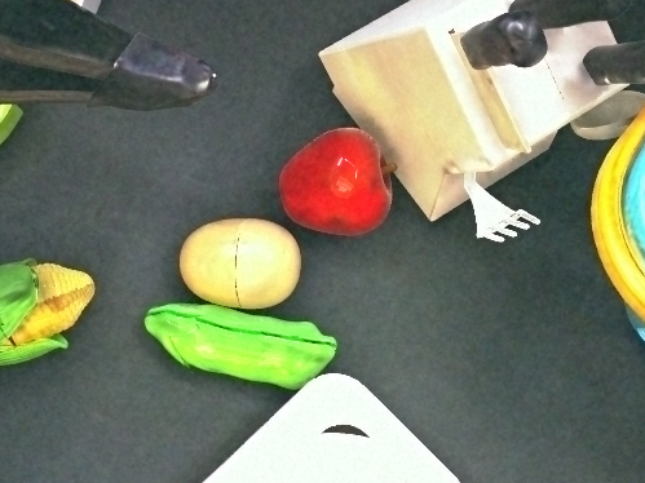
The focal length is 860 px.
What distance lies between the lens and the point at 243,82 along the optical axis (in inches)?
18.63

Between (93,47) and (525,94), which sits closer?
(93,47)

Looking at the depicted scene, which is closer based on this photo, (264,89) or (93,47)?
(93,47)

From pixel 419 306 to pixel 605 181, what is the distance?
0.140 m

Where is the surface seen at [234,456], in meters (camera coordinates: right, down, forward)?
(-0.038, 0.093, 0.371)

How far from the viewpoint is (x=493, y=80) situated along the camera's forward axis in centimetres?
31.7

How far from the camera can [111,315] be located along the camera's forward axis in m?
0.428

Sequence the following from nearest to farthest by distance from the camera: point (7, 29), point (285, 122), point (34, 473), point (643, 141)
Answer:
point (7, 29) < point (643, 141) < point (34, 473) < point (285, 122)

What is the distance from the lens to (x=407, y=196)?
449mm

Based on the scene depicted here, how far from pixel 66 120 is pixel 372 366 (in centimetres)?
21.3

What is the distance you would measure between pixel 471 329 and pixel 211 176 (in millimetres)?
157

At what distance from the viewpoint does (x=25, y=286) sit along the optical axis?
0.386 meters

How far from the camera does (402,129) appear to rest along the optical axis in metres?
0.402

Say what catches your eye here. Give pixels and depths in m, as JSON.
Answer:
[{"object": "pea pod", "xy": [220, 353], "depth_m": 0.394}, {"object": "toy knife", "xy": [521, 44], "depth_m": 0.259}]

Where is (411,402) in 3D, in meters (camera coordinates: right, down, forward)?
(0.043, 0.077, 0.412)

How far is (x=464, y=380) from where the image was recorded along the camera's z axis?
0.416 metres

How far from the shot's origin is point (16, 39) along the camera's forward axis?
21.3 cm

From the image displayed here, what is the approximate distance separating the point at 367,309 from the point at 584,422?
0.383 ft
